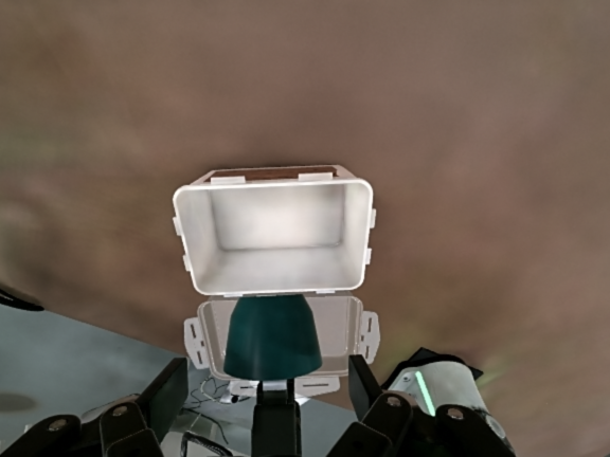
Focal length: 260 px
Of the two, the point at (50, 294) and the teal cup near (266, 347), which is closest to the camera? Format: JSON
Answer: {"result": "teal cup near (266, 347)"}
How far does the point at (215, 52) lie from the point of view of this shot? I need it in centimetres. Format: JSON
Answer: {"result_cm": 31.0}
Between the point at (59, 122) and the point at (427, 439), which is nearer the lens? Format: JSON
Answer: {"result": "point at (427, 439)"}
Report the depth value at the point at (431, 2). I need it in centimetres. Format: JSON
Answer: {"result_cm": 31.0}
